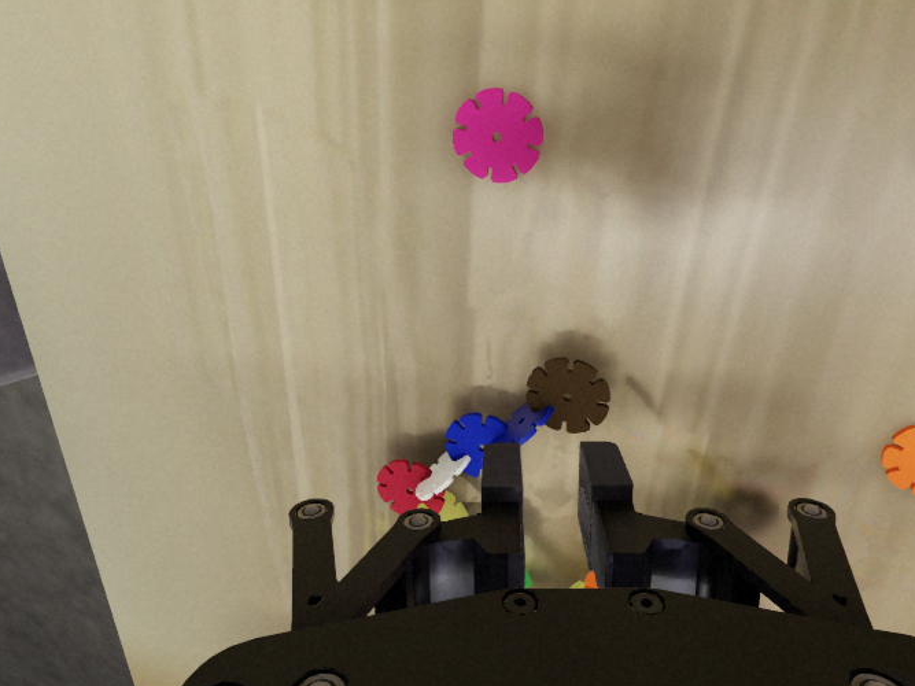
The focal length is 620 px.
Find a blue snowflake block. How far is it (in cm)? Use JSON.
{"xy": [461, 436], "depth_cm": 25.5}
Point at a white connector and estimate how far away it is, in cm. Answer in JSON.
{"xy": [439, 471], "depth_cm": 26.6}
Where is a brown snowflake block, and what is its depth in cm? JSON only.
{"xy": [575, 416], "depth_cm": 23.7}
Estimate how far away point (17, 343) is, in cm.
50.3
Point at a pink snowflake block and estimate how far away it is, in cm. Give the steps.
Position in the image: (493, 98)
Edge pixels: (476, 96), (513, 164)
Size in pixels = √((513 − 476)² + (164 − 96)²) = 77 px
True size ≈ 2.6 cm
Distance = focal length × true size ÷ size in pixels = 620 × 2.6 ÷ 77 = 20.9 cm
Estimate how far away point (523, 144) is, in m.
0.214
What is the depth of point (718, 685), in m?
0.067
